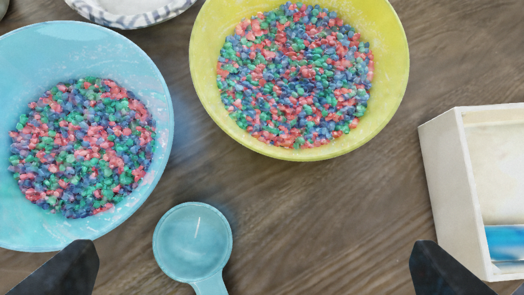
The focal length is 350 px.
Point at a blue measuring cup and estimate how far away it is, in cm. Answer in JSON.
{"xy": [188, 238], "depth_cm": 30.6}
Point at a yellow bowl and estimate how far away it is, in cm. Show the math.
Pixel: (379, 14)
Endpoints: (192, 80), (407, 80)
Apparent span = 407 - 192 = 215 px
Physical span ≈ 17.0 cm
Distance from the camera = focal length × physical span / apparent span = 350 × 17.0 / 215 = 27.7 cm
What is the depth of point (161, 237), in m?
0.290
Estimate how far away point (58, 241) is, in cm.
24.7
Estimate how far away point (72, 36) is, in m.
0.285
